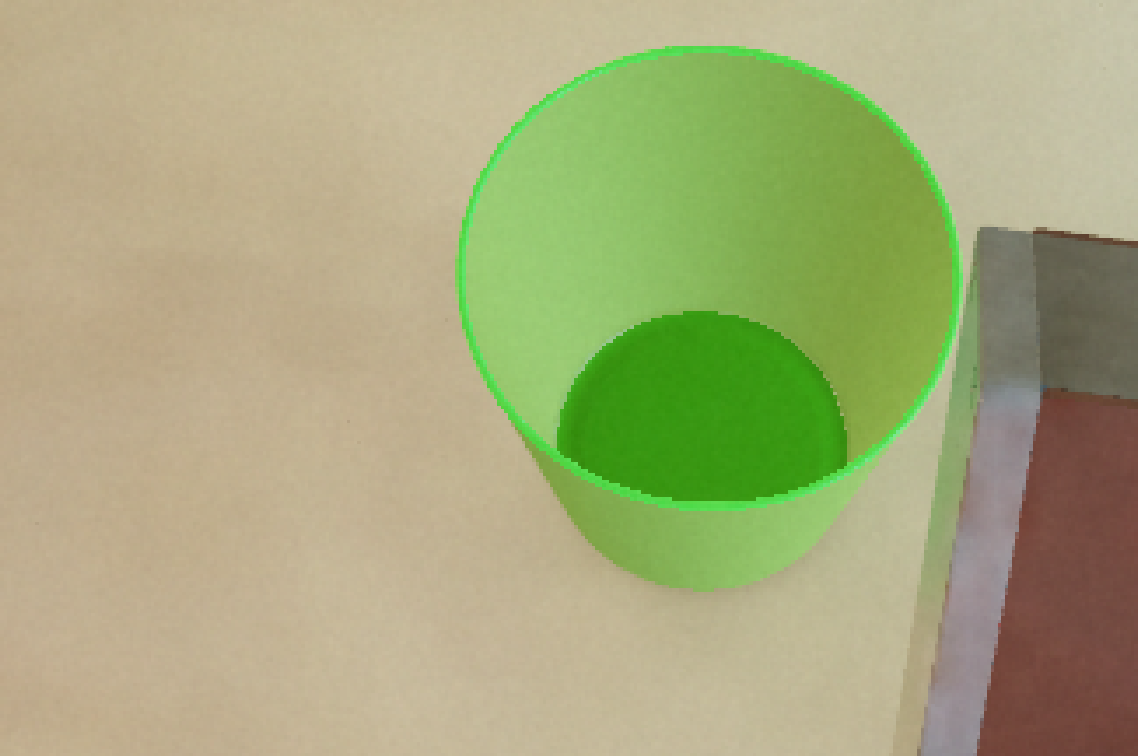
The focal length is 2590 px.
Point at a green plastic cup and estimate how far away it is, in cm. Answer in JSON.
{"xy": [646, 257], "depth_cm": 45.5}
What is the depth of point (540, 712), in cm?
45.0
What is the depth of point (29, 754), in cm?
44.0
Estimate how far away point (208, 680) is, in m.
0.45
